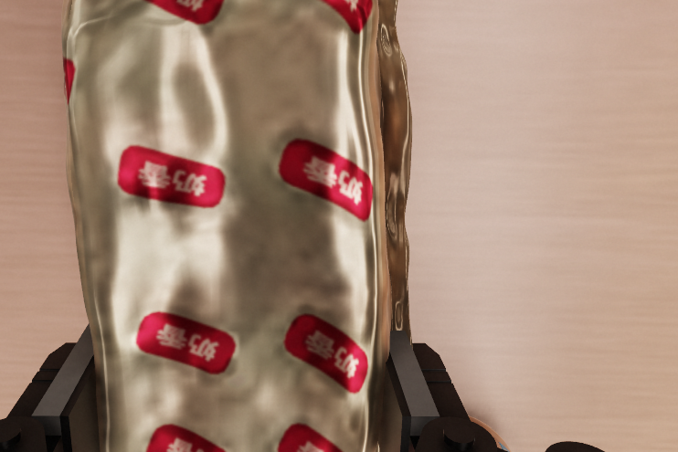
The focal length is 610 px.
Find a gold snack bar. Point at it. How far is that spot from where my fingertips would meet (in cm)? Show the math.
Where the fingertips would meet: pixel (246, 361), depth ≈ 14.4 cm
Gold snack bar: pixel (270, 394), depth ≈ 12.4 cm
Ahead = object depth - fingertip depth = 12.4 - 14.4 = -2.0 cm
Right of the fingertips ≈ 0.6 cm
Down from the fingertips ≈ 0.1 cm
Straight-line distance = √(ahead² + right² + down²) = √((-2.0)² + 0.6² + 0.1²) = 2.1 cm
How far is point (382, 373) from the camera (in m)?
0.12
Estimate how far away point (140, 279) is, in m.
0.12
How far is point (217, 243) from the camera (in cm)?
11.7
